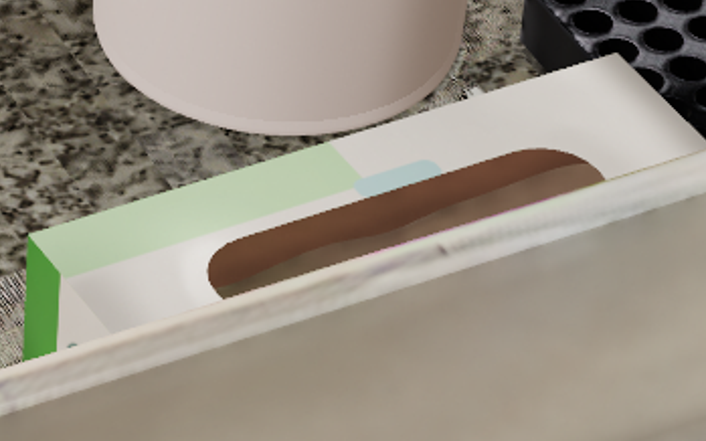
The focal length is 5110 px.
The real-world distance between the spot at pixel column 393, row 243 and the spot at pixel column 225, row 217 is approximately 0.3 feet.
From the lens, the spot at pixel column 225, row 217 is about 5.2 feet away.
The vector from the spot at pixel column 29, row 185 to the spot at pixel column 334, row 225 has a length of 0.4 feet.
The spot at pixel column 587, row 433 lies at a distance from the spot at pixel column 229, row 152 of about 0.6 feet.
The scene depth at the spot at pixel column 393, row 243 is 5.4 feet.
Seen from the camera, the spot at pixel column 29, row 185 lies at a depth of 5.5 feet.
The estimated depth of the spot at pixel column 587, row 433 from the camera is 5.2 feet.
